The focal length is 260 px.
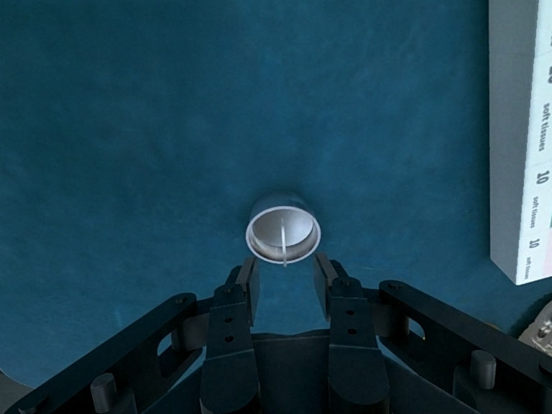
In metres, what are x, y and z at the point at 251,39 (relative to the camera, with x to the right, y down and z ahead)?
(-0.012, -0.084, 0.128)

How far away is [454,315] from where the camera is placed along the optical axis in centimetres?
8.1

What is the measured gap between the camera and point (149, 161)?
0.164m

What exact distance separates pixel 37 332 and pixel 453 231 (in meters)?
0.408

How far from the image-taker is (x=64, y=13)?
0.122 meters

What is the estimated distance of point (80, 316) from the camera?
0.256m

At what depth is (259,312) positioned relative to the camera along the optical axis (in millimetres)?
257

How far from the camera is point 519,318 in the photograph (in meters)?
0.272

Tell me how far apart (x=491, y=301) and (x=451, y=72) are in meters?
0.240

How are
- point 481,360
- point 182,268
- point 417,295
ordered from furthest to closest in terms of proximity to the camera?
point 182,268
point 417,295
point 481,360

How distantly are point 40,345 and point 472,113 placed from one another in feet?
1.462

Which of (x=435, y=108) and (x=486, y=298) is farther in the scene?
(x=486, y=298)

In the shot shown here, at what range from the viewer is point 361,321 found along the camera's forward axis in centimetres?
7.4

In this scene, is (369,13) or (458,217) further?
(458,217)

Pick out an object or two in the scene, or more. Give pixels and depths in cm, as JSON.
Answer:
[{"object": "round silver metal container", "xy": [290, 216], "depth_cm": 18.2}]

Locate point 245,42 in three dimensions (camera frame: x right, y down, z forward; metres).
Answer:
(-0.015, -0.083, 0.129)

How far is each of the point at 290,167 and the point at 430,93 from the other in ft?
0.299

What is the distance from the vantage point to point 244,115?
149mm
